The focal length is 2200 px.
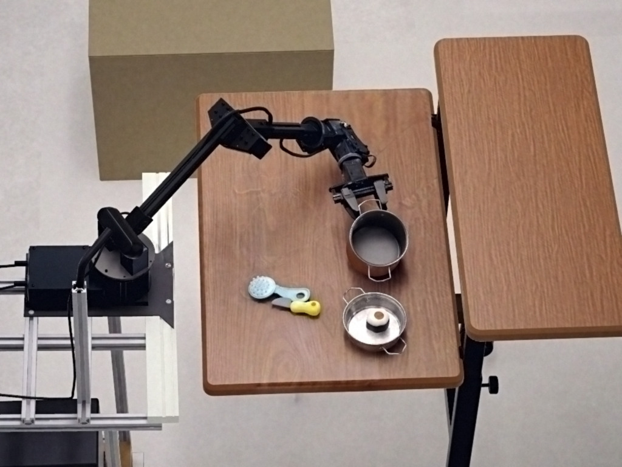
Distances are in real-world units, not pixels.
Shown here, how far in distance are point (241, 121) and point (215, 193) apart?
0.980 feet

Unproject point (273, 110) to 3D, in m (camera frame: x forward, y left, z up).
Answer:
(3.786, 0.064, 0.212)

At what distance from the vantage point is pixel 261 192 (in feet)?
12.063

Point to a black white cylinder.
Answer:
(375,321)

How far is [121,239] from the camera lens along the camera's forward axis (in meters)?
3.149

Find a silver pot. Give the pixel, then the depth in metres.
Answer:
(395,328), 3.513 metres

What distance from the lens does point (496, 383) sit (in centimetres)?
355.3

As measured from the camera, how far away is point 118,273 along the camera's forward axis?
134.94 inches

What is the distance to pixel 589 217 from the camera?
3497mm

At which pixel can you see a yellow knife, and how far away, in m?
(305, 307), 3.517 m

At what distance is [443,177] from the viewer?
3889 mm

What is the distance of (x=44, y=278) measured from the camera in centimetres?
345.5

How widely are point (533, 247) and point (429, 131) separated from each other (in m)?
0.392

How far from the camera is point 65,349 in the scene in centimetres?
348.1

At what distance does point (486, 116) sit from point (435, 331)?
0.377m

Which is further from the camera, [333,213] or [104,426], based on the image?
[333,213]

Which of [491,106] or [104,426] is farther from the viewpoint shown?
[491,106]

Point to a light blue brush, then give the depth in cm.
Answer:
(265, 285), 354.2 cm

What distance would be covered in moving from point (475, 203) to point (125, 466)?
836 mm

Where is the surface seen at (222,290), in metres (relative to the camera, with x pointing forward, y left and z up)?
(3.553, 0.143, -0.093)
